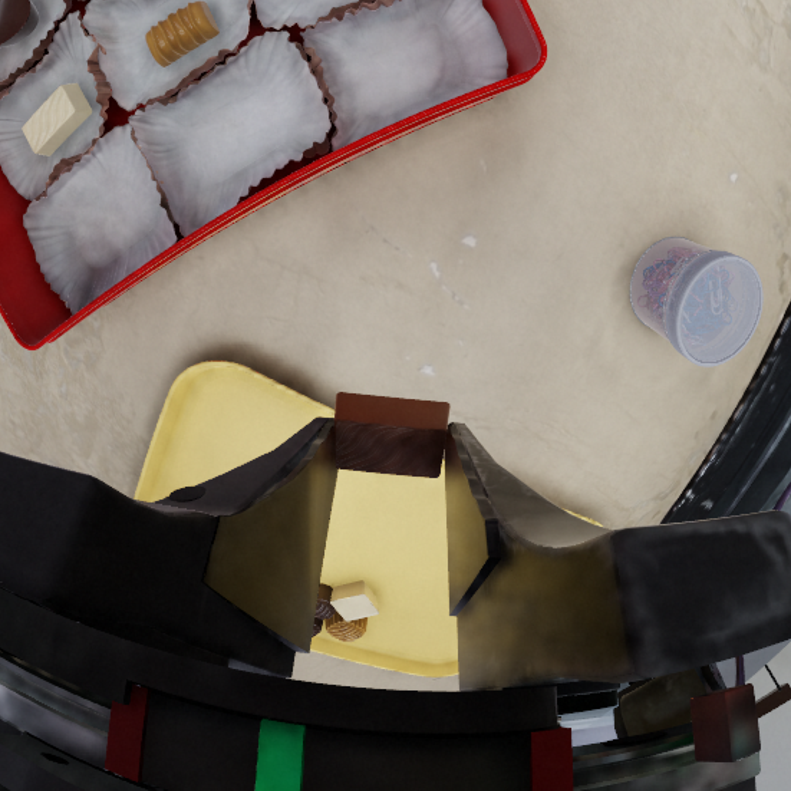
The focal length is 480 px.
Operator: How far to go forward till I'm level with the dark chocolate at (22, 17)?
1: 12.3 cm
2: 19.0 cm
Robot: 1
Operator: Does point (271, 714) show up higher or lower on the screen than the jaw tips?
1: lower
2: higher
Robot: 1
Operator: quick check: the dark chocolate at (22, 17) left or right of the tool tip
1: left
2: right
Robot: 1
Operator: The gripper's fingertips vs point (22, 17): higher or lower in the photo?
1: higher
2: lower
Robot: 2
